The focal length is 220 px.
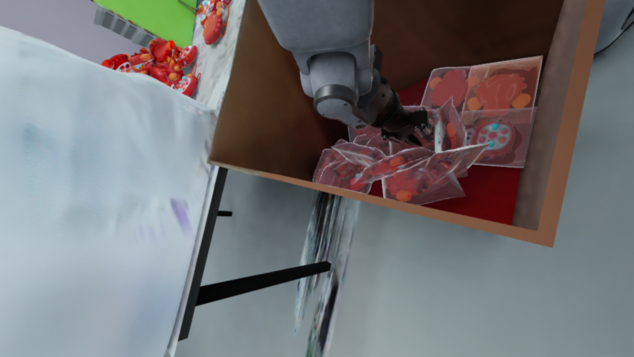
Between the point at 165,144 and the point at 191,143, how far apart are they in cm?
5.5

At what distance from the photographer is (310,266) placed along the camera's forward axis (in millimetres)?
1000

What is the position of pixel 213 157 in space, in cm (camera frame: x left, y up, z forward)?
(24.3, 4.9, 50.7)

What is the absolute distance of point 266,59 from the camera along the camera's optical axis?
0.563 meters

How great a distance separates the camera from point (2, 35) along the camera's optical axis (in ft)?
1.089

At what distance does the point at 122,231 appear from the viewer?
0.425m

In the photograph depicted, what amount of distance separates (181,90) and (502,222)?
930 mm

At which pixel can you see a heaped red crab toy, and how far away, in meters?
(136, 62), 0.738 meters

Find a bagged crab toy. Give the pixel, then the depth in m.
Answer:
(515, 80), 0.483 m

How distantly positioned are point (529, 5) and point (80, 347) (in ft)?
3.414

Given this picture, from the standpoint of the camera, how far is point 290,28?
0.647 ft

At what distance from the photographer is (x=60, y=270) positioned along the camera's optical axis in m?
0.373

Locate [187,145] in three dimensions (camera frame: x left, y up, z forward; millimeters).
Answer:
(312, 80, 523)

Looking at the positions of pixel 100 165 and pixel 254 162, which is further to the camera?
pixel 254 162

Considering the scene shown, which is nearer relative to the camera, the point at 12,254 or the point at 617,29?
the point at 12,254

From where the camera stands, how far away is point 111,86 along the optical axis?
0.409 m

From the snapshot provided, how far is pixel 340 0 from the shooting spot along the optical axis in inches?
6.66

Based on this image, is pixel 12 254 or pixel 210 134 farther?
pixel 210 134

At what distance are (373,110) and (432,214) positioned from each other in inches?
7.55
